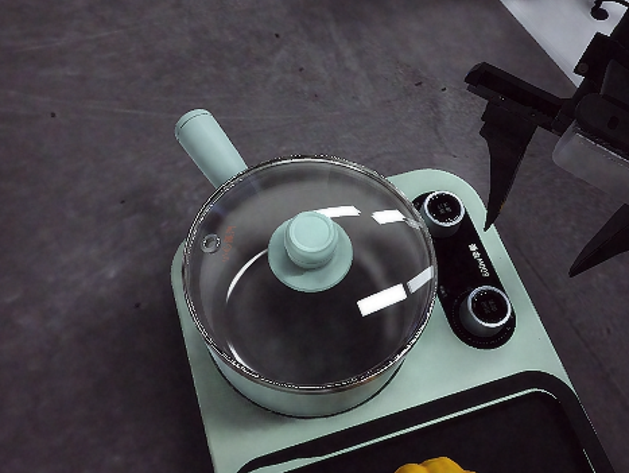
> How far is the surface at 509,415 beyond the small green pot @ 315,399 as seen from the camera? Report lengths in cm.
7.2 cm.
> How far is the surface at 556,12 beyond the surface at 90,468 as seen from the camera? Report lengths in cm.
22.1 cm.
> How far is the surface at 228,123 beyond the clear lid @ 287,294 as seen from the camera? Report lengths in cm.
24.8 cm.
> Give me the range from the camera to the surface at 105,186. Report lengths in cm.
56.1 cm.
